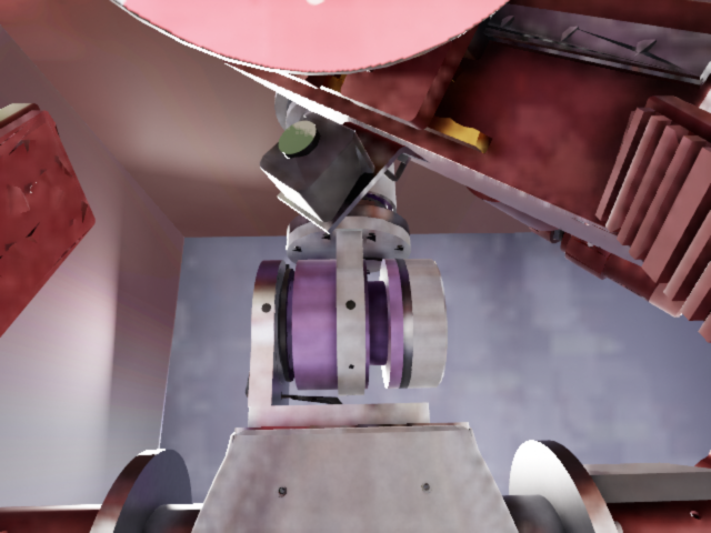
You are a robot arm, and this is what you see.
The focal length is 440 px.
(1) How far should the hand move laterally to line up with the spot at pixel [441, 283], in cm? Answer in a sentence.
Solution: With respect to the gripper tips, the lateral displacement of the spot at pixel [441, 283] is 8 cm right.
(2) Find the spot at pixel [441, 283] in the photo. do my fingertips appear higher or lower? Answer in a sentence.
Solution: In the photo, the fingertips appear higher than the spot at pixel [441, 283].
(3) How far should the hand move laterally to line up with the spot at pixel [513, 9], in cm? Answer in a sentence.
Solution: With respect to the gripper tips, the lateral displacement of the spot at pixel [513, 9] is 4 cm right.
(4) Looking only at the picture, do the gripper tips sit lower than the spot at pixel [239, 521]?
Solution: No.
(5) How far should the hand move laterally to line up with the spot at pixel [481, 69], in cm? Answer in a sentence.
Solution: With respect to the gripper tips, the lateral displacement of the spot at pixel [481, 69] is 3 cm right.
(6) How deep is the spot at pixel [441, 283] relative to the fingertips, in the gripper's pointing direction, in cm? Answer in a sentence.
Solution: The remaining forward travel before the fingers are even with the spot at pixel [441, 283] is 21 cm.
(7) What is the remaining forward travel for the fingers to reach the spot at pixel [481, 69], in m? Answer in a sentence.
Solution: The axial distance from the jaws to the spot at pixel [481, 69] is 0.04 m.
